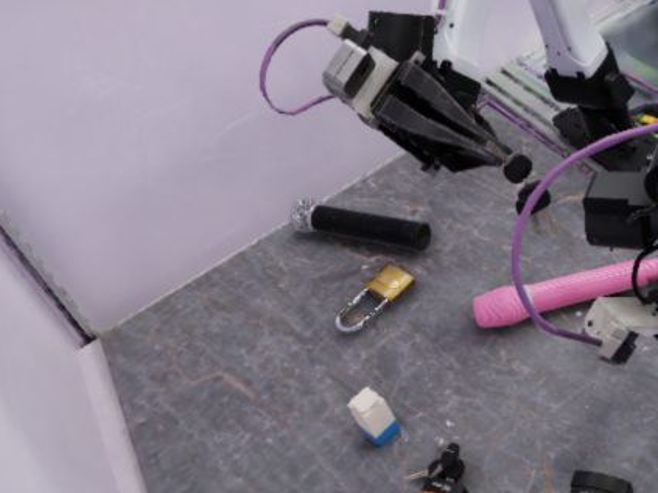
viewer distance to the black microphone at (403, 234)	135 cm
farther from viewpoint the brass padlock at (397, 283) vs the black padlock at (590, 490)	the brass padlock
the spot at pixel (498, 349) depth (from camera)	119 cm
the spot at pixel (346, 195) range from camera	152 cm
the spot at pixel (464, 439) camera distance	111 cm
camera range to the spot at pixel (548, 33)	121 cm
